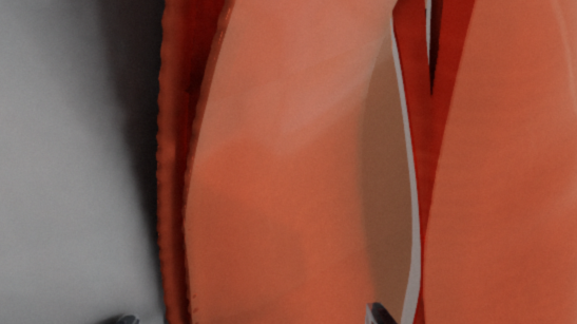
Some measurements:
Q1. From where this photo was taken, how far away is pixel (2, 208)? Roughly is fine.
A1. 0.09m

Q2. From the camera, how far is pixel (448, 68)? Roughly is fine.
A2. 0.10m

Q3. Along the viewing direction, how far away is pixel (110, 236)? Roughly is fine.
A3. 0.10m

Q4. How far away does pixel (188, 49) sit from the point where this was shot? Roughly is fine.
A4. 0.08m

